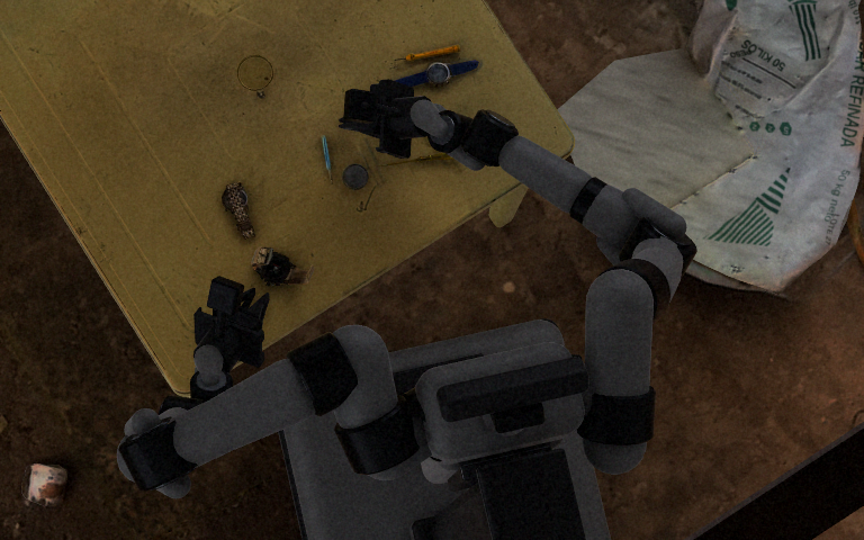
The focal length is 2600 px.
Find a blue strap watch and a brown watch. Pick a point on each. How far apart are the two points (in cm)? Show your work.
Blue strap watch: at (440, 71), depth ≈ 372.7 cm
Brown watch: at (231, 196), depth ≈ 367.6 cm
Gap in the image plane ≈ 34.7 cm
Depth gap = 372.7 - 367.6 = 5.1 cm
Distance = sqrt(gap in the image plane^2 + depth gap^2) = sqrt(34.7^2 + 5.1^2) = 35.1 cm
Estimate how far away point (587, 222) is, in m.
3.486
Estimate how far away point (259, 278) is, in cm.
367.6
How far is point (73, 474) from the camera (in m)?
4.299
